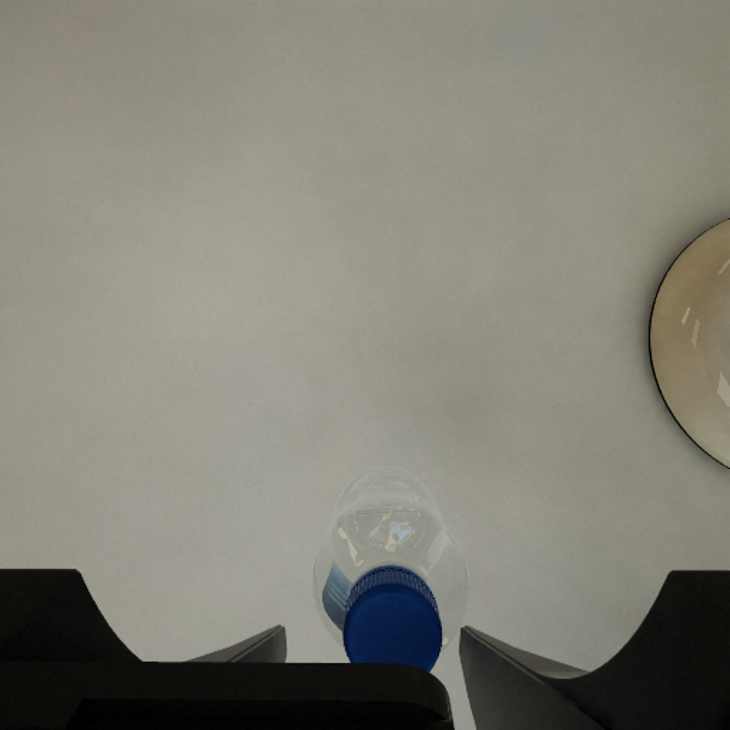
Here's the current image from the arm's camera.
How far is it, along the gripper's heading, from the fingertips to the clear water bottle seen at (358, 539) (m)? Round it. For the fingertips to be even with the clear water bottle seen at (358, 539), the arm must advance 0.03 metres.
how far is pixel (151, 360) away from the gripper tips
Use m. Round it. Distance from the fingertips to pixel (151, 360): 0.23 metres.
Is pixel (422, 360) on the gripper's line, within 0.022 metres? Yes or no? No
I need to know whether pixel (4, 234) is less than 0.2 metres from the hand's fingertips. Yes or no? No
